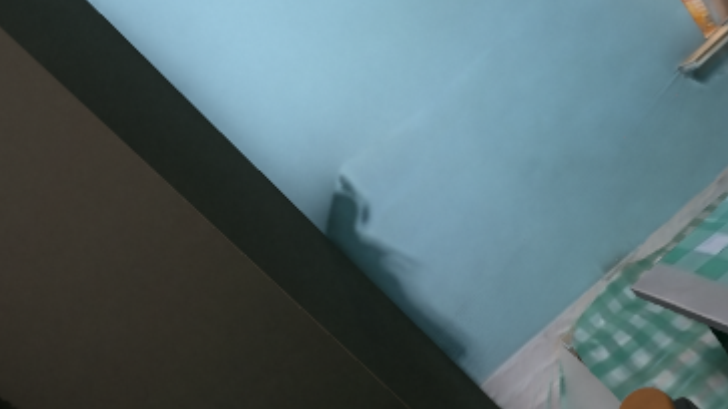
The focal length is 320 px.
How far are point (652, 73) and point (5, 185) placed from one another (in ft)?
4.404

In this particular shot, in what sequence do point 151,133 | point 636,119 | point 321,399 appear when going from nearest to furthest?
point 321,399 < point 151,133 < point 636,119

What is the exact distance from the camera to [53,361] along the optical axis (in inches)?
18.91

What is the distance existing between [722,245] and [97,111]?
82.3cm

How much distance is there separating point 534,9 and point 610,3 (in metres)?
0.214

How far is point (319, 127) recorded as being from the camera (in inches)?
34.35

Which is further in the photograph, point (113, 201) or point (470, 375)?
point (470, 375)

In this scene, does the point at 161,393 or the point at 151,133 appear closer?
the point at 161,393

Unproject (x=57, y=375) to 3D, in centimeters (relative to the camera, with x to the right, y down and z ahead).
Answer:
(-40.2, 23.6, 48.1)

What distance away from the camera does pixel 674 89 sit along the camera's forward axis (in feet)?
2.616

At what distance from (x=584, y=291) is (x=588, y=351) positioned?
18.0 centimetres

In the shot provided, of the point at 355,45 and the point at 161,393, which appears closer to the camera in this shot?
the point at 161,393

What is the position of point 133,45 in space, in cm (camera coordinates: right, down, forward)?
(-53.9, -38.0, 89.6)

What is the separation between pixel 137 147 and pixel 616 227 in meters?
1.104

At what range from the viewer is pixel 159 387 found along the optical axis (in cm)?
47.3

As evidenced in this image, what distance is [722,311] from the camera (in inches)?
11.11

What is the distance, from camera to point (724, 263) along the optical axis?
319mm

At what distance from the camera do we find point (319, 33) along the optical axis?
862mm

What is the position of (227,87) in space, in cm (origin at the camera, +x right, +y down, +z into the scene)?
(-32.4, -28.9, 88.4)

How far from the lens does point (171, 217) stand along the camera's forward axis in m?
0.461

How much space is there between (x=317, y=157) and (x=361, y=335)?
500 millimetres

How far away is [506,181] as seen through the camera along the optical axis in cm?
84.2

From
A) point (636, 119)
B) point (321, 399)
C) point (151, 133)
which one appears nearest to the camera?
point (321, 399)
